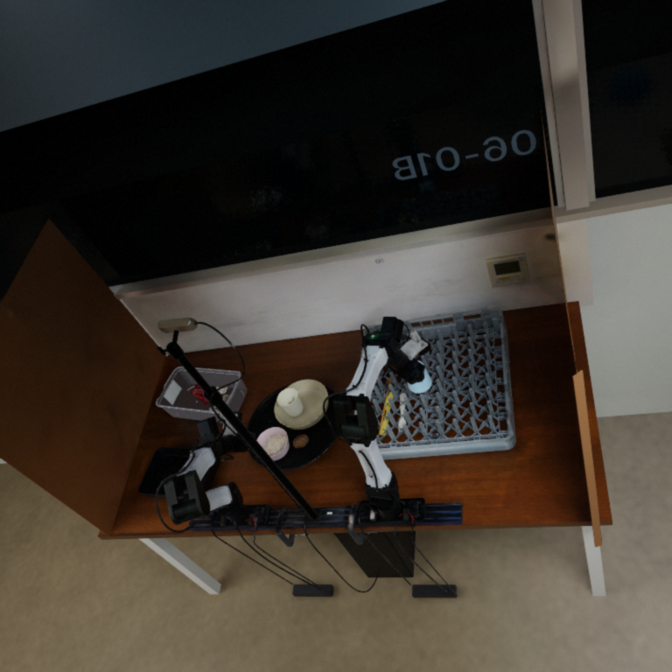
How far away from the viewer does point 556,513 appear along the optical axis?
5.957ft

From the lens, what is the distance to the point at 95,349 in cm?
239.0

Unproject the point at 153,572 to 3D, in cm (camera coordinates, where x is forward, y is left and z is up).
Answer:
(301.7, 83.2, -108.0)

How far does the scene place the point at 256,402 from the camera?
2460 millimetres

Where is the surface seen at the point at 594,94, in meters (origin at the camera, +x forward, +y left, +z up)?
(1.748, -0.684, 0.637)

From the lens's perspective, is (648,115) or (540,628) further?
(540,628)

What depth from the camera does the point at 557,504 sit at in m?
1.83

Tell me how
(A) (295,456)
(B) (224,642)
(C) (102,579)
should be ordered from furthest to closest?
(C) (102,579)
(B) (224,642)
(A) (295,456)

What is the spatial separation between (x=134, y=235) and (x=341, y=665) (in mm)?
1757

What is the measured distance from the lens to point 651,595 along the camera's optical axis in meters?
2.28

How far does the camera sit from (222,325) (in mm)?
2606

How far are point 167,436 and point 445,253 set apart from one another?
4.055 feet

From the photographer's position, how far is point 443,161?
1.96 metres

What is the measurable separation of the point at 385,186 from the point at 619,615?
1.66m

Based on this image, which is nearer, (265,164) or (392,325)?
(392,325)

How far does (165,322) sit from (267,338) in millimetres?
1210

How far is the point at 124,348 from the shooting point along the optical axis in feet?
8.36
